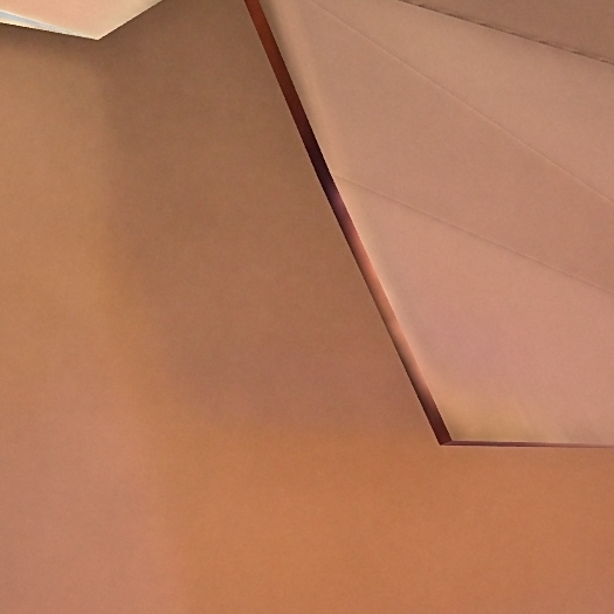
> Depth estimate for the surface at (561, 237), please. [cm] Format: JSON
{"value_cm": 22}
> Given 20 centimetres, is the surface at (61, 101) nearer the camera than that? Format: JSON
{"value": false}
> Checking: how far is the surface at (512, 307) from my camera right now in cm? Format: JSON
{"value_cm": 20}
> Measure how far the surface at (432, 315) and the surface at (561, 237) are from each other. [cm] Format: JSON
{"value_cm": 4}
